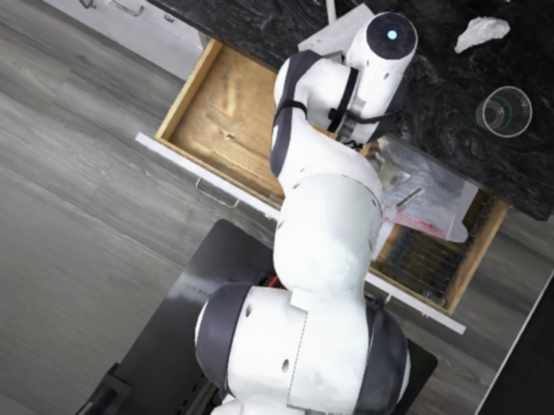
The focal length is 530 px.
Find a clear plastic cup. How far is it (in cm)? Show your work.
Location: (498, 111)
Endpoints: (489, 129), (525, 94)
Span in pixels = √((525 - 489)² + (129 - 94)²) = 50 px
Actual span ≈ 9.8 cm
Distance from the camera = focal length · actual span / span in pixels = 530 · 9.8 / 50 = 103.9 cm
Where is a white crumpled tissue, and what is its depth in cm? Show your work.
Location: (478, 32)
Endpoints: (457, 38), (506, 21)
Span in pixels = √((506 - 457)² + (38 - 21)²) = 52 px
Actual span ≈ 10.2 cm
Distance from the camera = focal length · actual span / span in pixels = 530 · 10.2 / 52 = 104.0 cm
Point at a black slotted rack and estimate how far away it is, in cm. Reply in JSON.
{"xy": [394, 265], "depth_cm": 123.5}
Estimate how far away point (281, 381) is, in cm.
50.0
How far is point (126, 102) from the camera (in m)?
1.96
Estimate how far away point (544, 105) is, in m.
1.11
